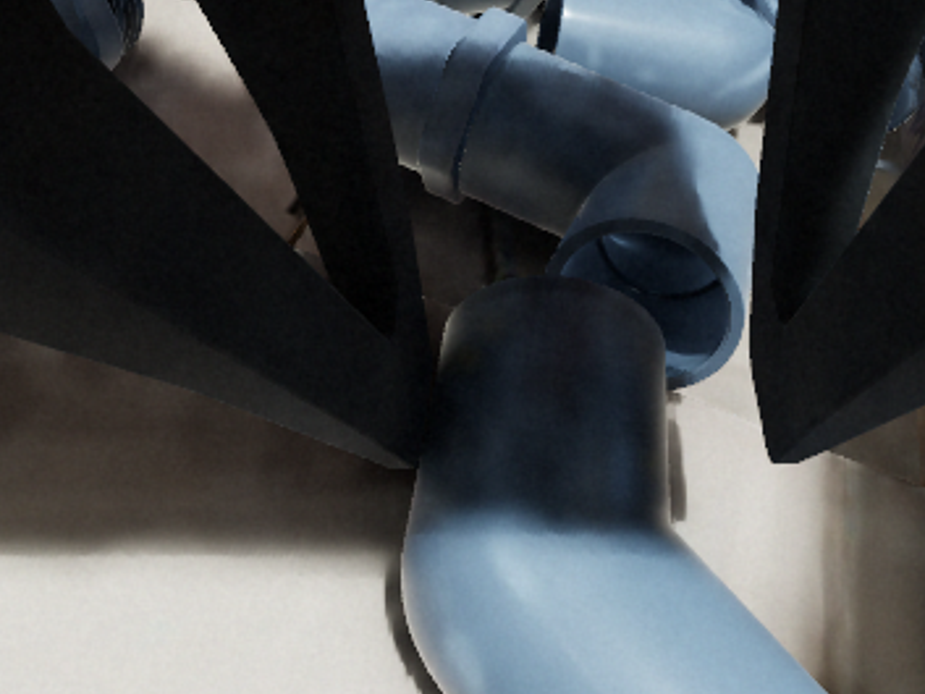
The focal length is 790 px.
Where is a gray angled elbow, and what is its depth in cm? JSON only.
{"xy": [627, 645], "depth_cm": 6.1}
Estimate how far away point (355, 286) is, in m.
0.076
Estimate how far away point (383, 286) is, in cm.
7.6
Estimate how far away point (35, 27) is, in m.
0.032
